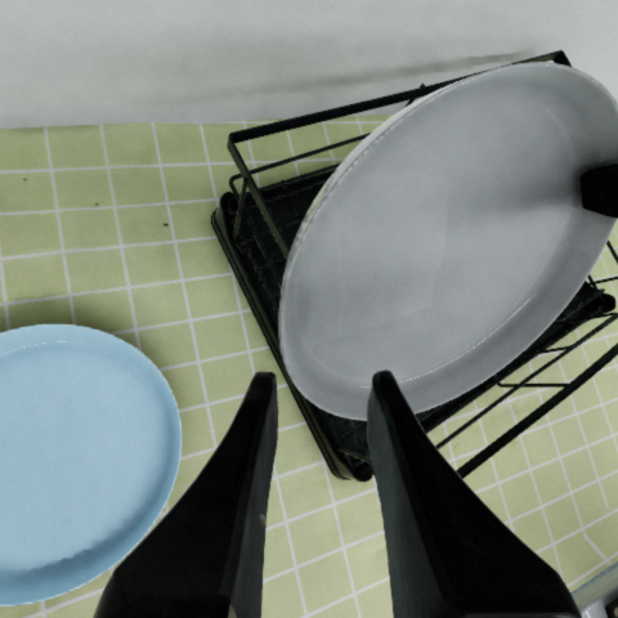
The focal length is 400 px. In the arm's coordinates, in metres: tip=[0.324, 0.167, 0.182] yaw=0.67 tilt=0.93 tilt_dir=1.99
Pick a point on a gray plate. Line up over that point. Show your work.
Gray plate: at (479, 269)
Where the gripper would land: (228, 399)
Offset right in the picture ≈ 0.105 m
Offset up in the picture ≈ 0.067 m
Picture right, in the arm's axes = (cos(yaw), sin(yaw)) = (cos(0.67), sin(0.67)) = (0.784, 0.621)
Picture up, in the arm's axes = (-sin(yaw), cos(yaw)) = (-0.621, 0.784)
Move = offset right * picture right + offset up * picture up = 0.105 * (0.784, 0.621) + 0.067 * (-0.621, 0.784) = (0.041, 0.118) m
Goal = tip + move = (0.324, 0.167) + (0.041, 0.118) = (0.365, 0.285) m
Length of the move = sqrt(0.041^2 + 0.118^2) = 0.125 m
Already lined up (within 0.02 m)? 0.125 >= 0.02, so no
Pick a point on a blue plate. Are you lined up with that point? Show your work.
Blue plate: at (31, 449)
Where the gripper would land: (228, 399)
Offset right in the picture ≈ -0.144 m
Offset up in the picture ≈ -0.037 m
Picture right, in the arm's axes = (cos(yaw), sin(yaw)) = (cos(0.67), sin(0.67)) = (0.784, 0.621)
Picture up, in the arm's axes = (-sin(yaw), cos(yaw)) = (-0.621, 0.784)
Move = offset right * picture right + offset up * picture up = -0.144 * (0.784, 0.621) + (-0.037) * (-0.621, 0.784) = (-0.090, -0.118) m
Goal = tip + move = (0.324, 0.167) + (-0.090, -0.118) = (0.234, 0.049) m
Length of the move = sqrt((-0.090)^2 + (-0.118)^2) = 0.148 m
Lined up (within 0.02 m)? 0.148 >= 0.02, so no
